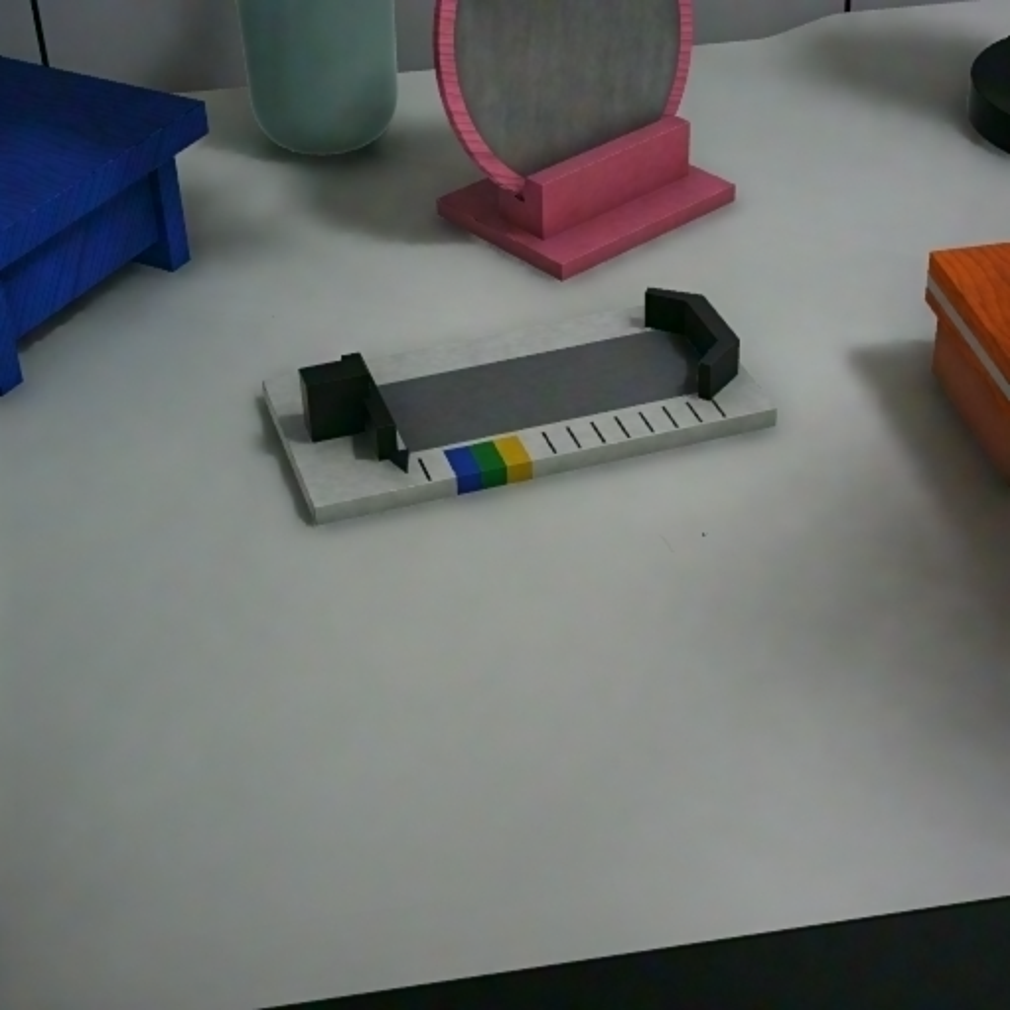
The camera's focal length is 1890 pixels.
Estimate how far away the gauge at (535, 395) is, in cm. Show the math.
Actual span ≈ 16.3 cm
Edge pixels: (286, 450), (739, 351)
Apparent span = √((739 - 286)² + (450 - 351)²) = 464 px
Distance from the camera = focal length × actual span / apparent span = 1890 × 16.3 / 464 = 66.4 cm
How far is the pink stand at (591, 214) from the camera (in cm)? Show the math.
Actual span ≈ 4.4 cm
Edge pixels: (573, 158), (607, 260)
Apparent span = √((607 - 573)² + (260 - 158)²) = 108 px
Distance from the camera = focal length × actual span / apparent span = 1890 × 4.4 / 108 = 77.0 cm
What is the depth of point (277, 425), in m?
0.678
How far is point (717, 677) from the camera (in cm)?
56.7
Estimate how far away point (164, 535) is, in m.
0.634
